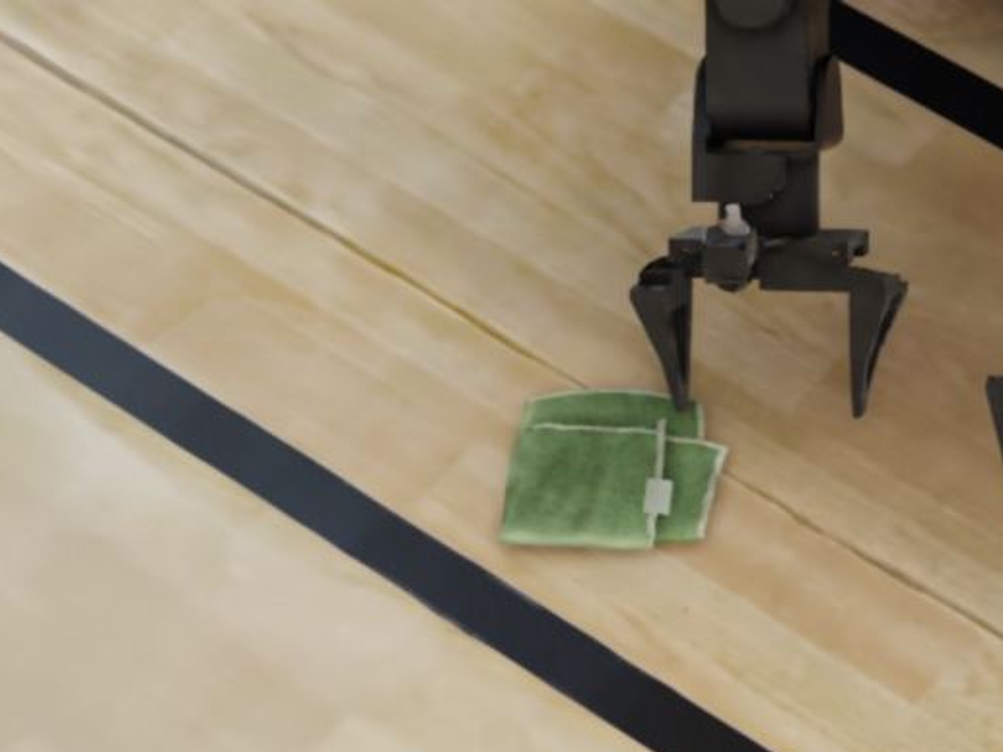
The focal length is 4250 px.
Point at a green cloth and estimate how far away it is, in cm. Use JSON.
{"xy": [572, 463], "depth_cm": 237.8}
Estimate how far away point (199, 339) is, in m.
2.46
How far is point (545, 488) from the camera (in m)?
2.37
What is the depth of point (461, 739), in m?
2.28
